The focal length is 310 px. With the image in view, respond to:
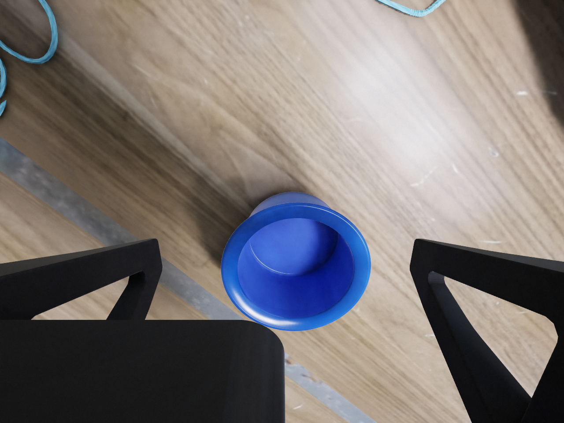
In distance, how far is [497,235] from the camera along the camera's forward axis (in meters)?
0.212

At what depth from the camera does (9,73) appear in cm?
16.9

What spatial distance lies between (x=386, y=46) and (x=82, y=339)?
0.610ft

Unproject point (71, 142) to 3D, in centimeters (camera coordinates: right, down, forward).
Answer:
(-12.6, -4.1, 18.4)

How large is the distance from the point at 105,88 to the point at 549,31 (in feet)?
0.805

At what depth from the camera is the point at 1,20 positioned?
0.523ft

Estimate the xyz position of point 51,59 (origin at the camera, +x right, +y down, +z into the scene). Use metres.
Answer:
(-0.125, -0.083, 0.167)

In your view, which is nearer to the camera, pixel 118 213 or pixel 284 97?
pixel 284 97

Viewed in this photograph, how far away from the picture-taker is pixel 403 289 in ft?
0.749

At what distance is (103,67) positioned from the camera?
0.169 metres

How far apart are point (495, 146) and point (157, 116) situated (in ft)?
0.674

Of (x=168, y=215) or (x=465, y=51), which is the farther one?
(x=168, y=215)

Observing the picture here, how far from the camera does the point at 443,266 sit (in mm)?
98

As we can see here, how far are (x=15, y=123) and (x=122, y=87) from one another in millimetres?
69

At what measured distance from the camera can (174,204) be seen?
0.656ft

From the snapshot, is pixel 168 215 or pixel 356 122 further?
pixel 168 215

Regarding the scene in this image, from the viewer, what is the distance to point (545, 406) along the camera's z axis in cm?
6.3

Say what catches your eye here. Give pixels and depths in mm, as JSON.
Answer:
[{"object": "loose yarn", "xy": [47, 9], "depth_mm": 155}, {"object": "blue bowl", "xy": [286, 279], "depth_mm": 214}]
